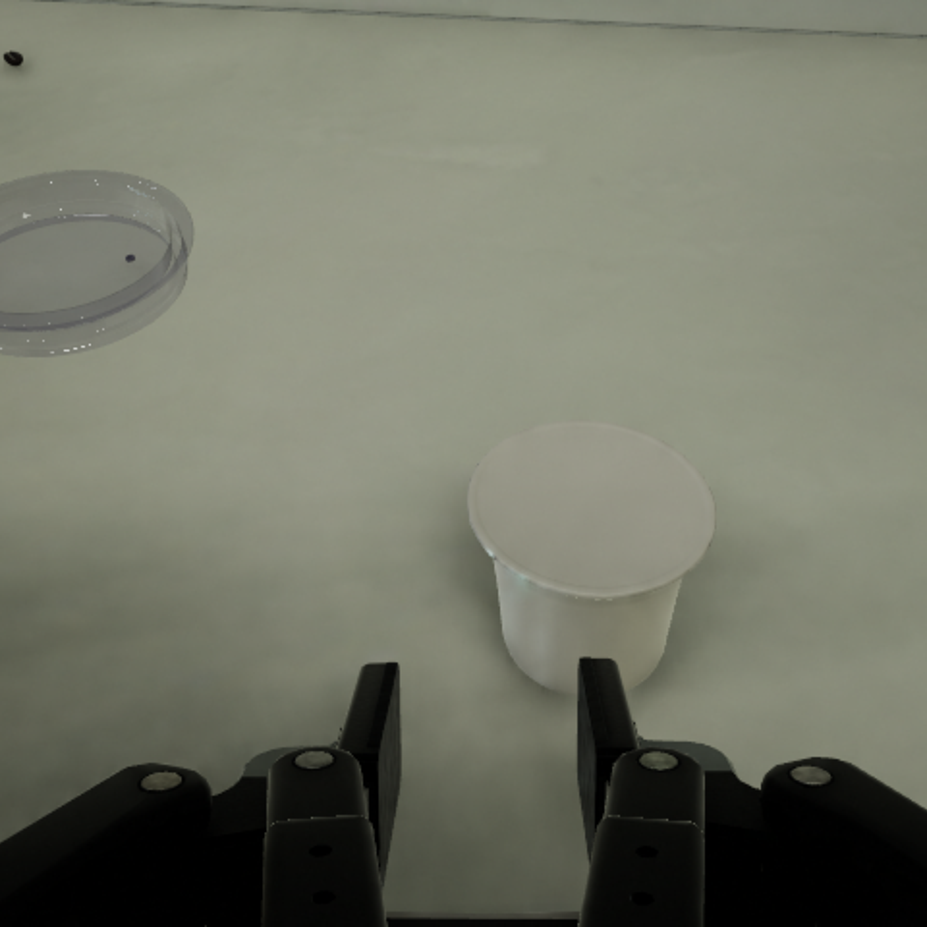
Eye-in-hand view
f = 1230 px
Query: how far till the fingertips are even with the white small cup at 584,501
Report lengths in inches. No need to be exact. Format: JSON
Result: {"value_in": 2}
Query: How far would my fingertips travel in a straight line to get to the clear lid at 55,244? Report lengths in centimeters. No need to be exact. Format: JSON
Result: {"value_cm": 25}
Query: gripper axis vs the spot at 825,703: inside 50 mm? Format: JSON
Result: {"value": false}
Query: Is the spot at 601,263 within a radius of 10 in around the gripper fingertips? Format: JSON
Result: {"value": true}
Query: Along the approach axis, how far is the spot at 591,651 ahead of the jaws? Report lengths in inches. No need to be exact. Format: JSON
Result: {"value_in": 2}
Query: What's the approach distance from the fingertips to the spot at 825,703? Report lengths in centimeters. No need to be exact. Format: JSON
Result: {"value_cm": 6}
